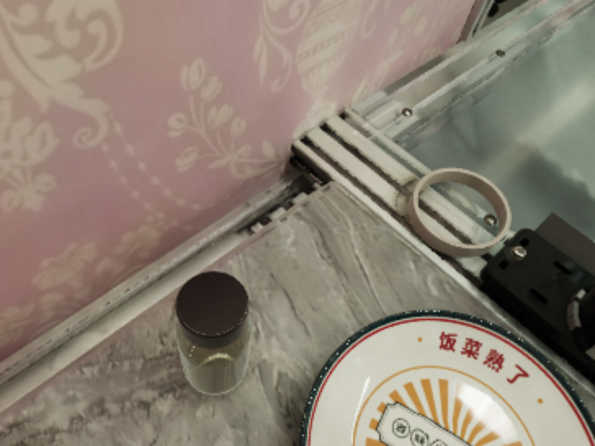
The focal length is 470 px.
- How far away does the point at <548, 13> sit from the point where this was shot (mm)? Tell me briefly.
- Roughly 702mm.
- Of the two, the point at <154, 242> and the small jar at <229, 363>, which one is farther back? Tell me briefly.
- The point at <154, 242>, I'd say.
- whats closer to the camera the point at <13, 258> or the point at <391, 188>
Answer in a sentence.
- That would be the point at <13, 258>.
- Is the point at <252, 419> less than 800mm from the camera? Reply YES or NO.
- YES.
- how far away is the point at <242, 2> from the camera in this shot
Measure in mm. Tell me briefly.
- 319mm from the camera.
